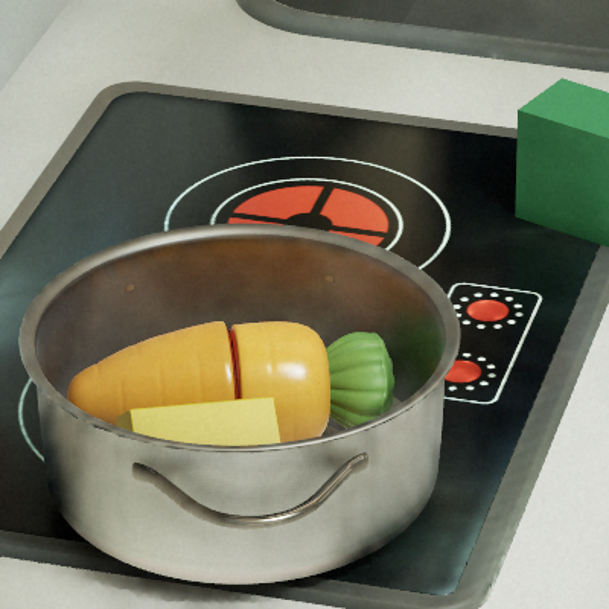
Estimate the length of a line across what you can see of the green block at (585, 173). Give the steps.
Physical span ≈ 4.9 cm
Edge pixels: (583, 238), (590, 86)
Span in the image = √((590 - 583)² + (238 - 86)²) = 152 px
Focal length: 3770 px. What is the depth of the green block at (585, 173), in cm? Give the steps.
Distance from the camera = focal length × physical span / span in the image = 3770 × 4.9 / 152 = 121.5 cm
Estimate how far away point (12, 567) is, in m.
1.043
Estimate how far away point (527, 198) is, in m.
1.205
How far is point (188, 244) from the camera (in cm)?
109.2
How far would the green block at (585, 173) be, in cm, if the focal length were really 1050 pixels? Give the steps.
Distance from the camera = focal length × physical span / span in the image = 1050 × 4.9 / 152 = 33.8 cm
